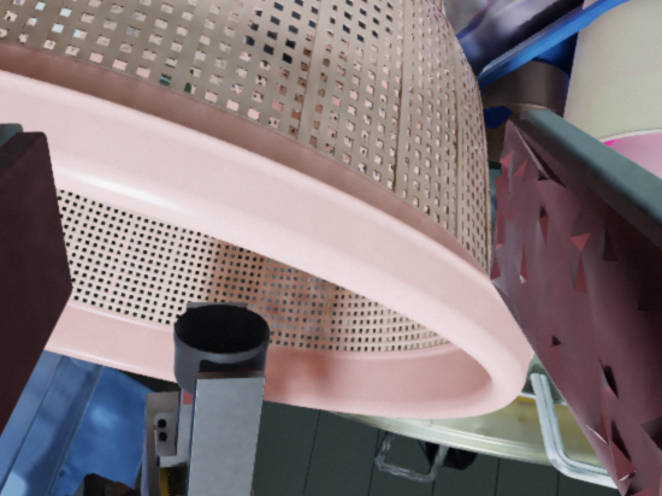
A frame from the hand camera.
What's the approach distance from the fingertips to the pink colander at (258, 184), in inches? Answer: roughly 3.1 inches
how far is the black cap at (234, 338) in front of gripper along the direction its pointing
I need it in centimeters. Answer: roughly 14.0 centimeters
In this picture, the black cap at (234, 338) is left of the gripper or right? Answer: left
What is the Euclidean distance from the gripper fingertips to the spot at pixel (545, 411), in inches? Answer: roughly 15.4 inches
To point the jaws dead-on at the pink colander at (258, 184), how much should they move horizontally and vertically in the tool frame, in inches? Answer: left 0.1 inches; down 1.1 inches
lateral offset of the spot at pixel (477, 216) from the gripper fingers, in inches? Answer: right 3.1 inches
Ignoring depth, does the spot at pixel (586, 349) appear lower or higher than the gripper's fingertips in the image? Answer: lower
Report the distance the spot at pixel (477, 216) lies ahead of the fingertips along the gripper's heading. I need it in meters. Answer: roughly 0.163 meters
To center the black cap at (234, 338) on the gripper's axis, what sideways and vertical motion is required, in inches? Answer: left 0.6 inches; down 4.5 inches
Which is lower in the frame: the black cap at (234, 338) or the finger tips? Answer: the black cap at (234, 338)
